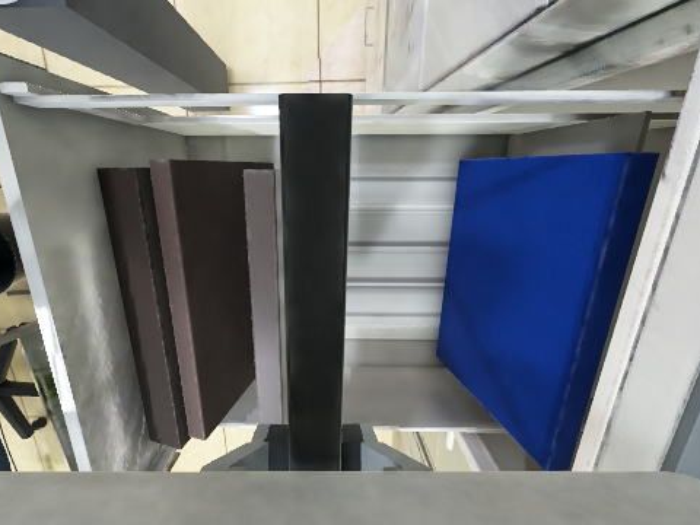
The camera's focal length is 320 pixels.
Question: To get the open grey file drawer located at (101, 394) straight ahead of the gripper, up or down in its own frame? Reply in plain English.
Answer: For pointing at the open grey file drawer located at (101, 394), the required vertical shift in the end effector's frame is down.

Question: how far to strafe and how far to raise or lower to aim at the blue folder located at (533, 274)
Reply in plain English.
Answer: 0.237 metres right and 0.069 metres up.

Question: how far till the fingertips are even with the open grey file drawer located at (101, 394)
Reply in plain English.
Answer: About 0.168 metres along the axis.

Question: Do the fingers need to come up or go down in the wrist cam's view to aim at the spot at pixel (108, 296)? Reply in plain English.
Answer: Up, as the camera sees it.

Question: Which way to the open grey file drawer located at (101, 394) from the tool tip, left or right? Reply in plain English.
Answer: left

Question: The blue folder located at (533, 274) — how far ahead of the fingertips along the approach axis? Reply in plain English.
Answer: About 0.214 metres along the axis.

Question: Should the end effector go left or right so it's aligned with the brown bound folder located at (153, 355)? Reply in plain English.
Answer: I'd say left.

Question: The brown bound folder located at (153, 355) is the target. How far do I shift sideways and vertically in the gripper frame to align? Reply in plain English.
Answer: The alignment correction needed for the brown bound folder located at (153, 355) in the end effector's frame is 0.164 metres left and 0.013 metres down.

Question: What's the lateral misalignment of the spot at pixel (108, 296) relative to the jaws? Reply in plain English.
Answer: 0.196 metres left to line up with the spot at pixel (108, 296).

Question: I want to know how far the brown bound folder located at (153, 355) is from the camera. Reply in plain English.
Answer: Approximately 0.329 metres.

